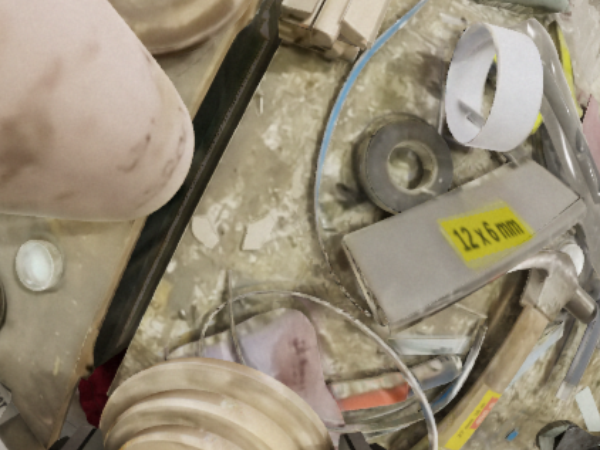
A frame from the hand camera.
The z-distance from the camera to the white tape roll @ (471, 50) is 25.2cm.
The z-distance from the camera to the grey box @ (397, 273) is 21.2cm.
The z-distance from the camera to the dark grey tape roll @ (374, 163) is 25.3cm.
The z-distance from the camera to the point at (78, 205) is 10.6cm.
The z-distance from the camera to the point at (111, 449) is 11.4cm.
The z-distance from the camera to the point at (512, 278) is 27.8cm.
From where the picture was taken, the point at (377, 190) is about 25.3cm away.
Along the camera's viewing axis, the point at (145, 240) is 30.1cm out.
